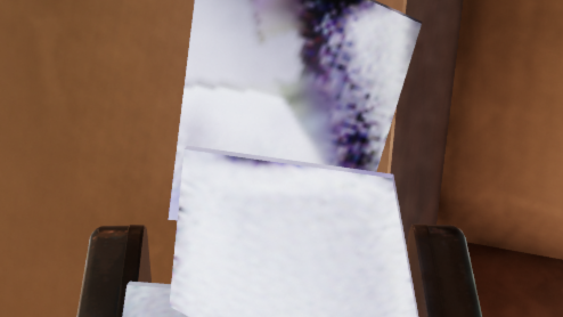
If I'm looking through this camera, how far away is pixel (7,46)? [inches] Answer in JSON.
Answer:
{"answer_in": 8.5}
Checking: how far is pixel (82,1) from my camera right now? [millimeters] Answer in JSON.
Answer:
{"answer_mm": 220}
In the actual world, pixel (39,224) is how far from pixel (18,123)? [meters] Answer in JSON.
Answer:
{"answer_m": 0.023}
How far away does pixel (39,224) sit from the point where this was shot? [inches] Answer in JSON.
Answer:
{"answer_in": 9.2}
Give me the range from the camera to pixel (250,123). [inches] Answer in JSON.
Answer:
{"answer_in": 5.5}
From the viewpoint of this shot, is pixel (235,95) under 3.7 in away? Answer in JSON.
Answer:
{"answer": false}
